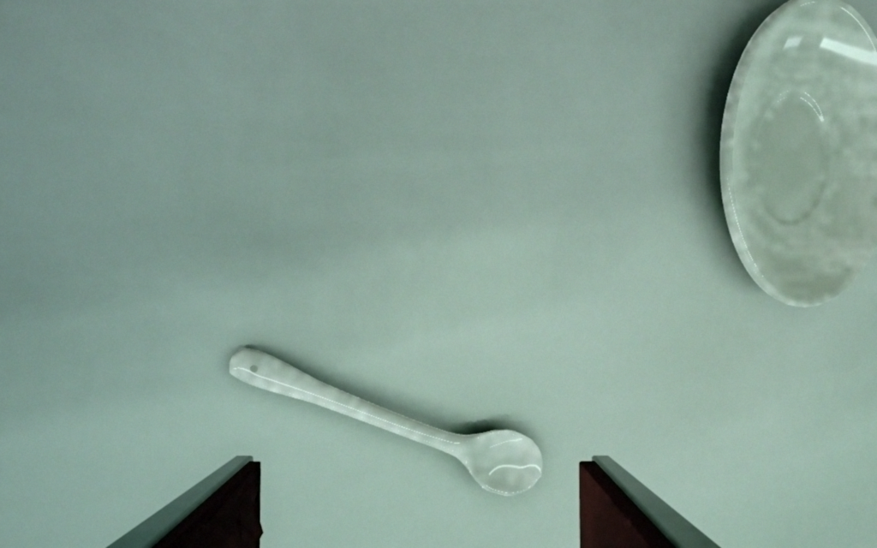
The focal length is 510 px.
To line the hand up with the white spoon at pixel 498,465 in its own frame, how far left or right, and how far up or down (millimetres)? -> The gripper should go 26 millimetres to the right and 22 millimetres down.
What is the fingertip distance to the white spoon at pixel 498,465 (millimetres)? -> I'd put it at 101 millimetres.
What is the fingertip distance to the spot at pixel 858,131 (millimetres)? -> I'd put it at 319 millimetres.
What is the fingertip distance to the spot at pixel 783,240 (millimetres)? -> I'd put it at 249 millimetres.
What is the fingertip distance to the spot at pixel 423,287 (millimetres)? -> I'd put it at 88 millimetres.
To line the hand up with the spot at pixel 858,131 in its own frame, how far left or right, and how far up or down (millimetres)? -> To center the spot at pixel 858,131 on the tool axis, the gripper moves 233 millimetres to the right and 133 millimetres up.
